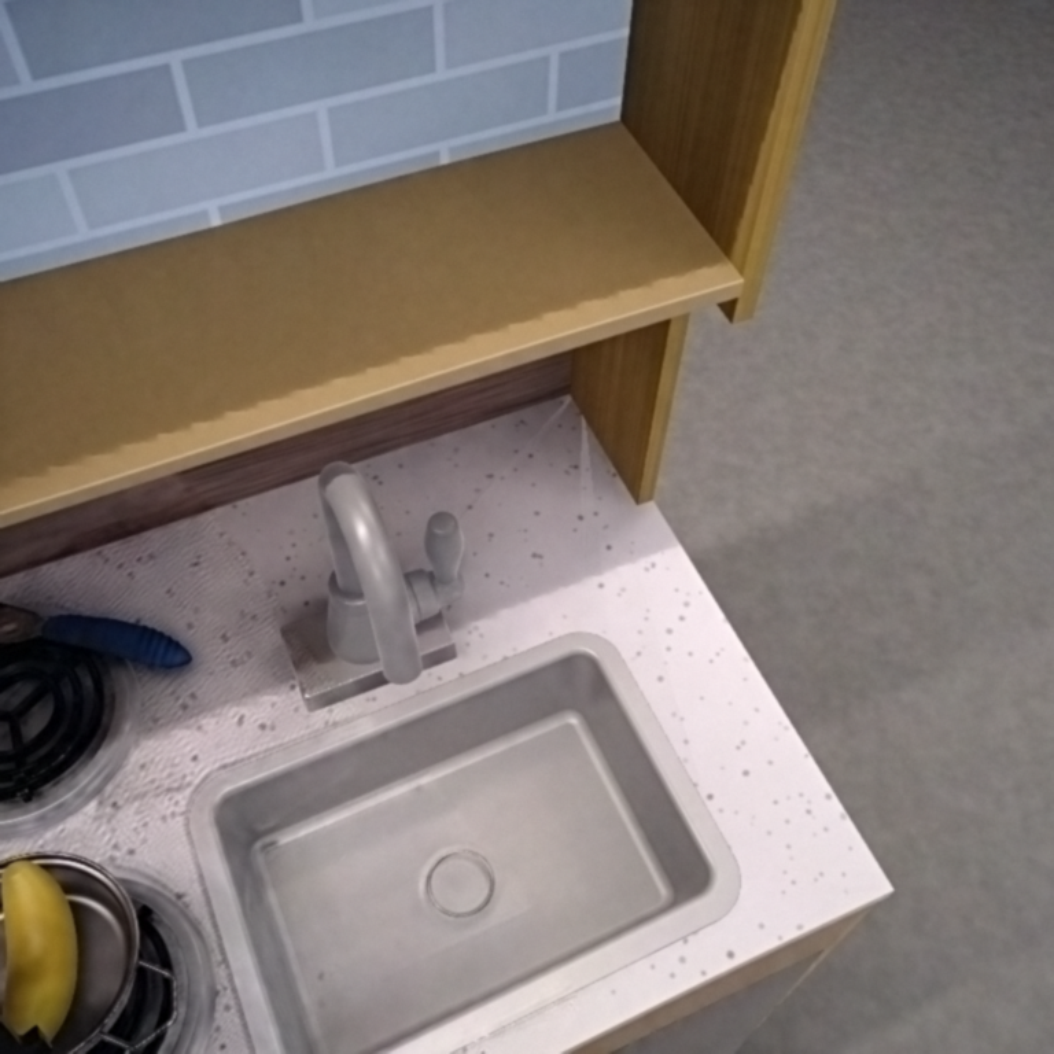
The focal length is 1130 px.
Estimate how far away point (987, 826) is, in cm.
125.8
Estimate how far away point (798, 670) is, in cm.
136.3
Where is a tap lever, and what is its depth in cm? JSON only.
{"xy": [443, 541], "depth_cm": 60.3}
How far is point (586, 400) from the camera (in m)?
0.76
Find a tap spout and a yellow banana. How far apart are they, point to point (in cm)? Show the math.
Tap spout: at (357, 526), depth ≈ 48.7 cm
Yellow banana: at (33, 999), depth ≈ 49.4 cm
Difference across the image ≈ 25.2 cm
Depth difference = 49.4 - 48.7 = 0.7 cm
Total distance = √(difference across the image² + depth difference²) = √(25.2² + 0.7²) = 25.2 cm
